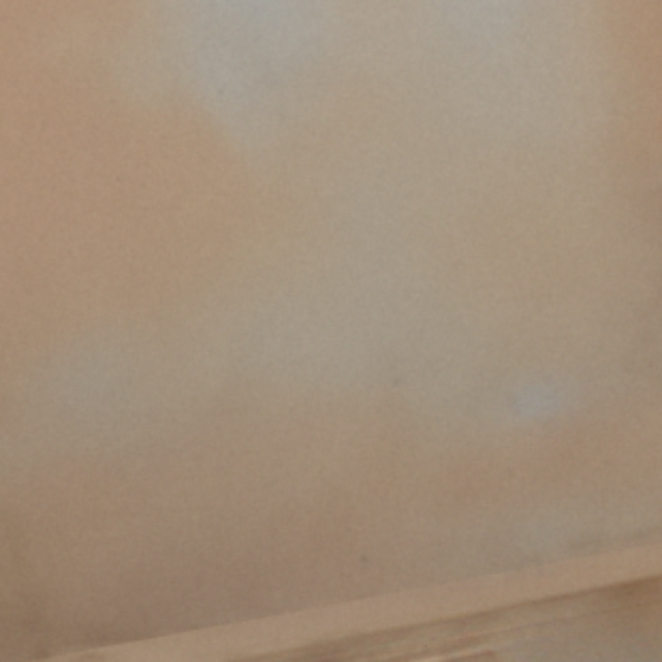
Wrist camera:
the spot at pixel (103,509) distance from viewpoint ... 1.94m
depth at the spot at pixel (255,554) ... 1.98m
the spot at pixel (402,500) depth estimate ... 1.99m
